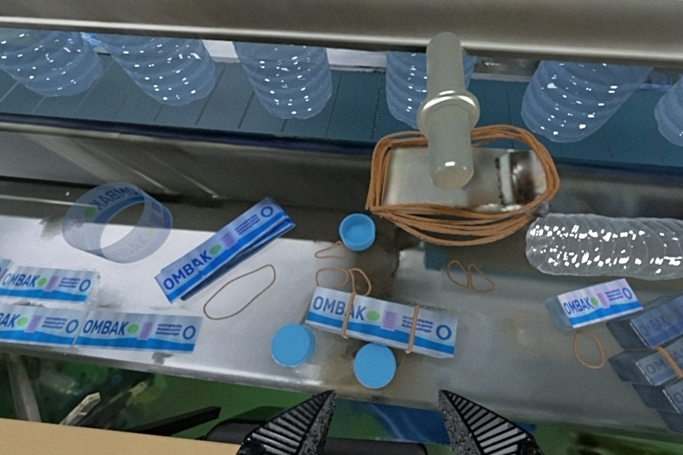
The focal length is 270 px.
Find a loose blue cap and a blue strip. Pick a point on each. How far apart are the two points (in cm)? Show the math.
Loose blue cap: at (369, 368), depth ~ 21.2 cm
Blue strip: at (136, 247), depth ~ 25.3 cm
Gap in the image plane ~ 23.5 cm
Depth gap = 25.3 - 21.2 = 4.1 cm
Total distance = sqrt(gap in the image plane**2 + depth gap**2) = sqrt(23.5**2 + 4.1**2) = 23.9 cm
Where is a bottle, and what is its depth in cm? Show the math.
Location: (626, 250)
Edge pixels: (628, 276), (632, 218)
Span in the image = sqrt((632 - 628)**2 + (276 - 218)**2) = 58 px
True span ~ 4.8 cm
Distance = focal length * true span / span in the image = 270 * 4.8 / 58 = 22.3 cm
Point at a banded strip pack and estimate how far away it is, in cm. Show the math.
Location: (365, 321)
Edge pixels: (310, 306), (455, 338)
Span in the image = sqrt((455 - 310)**2 + (338 - 306)**2) = 148 px
True span ~ 11.3 cm
Distance = focal length * true span / span in the image = 270 * 11.3 / 148 = 20.6 cm
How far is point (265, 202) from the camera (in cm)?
27.3
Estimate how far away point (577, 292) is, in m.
0.225
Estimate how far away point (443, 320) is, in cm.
20.9
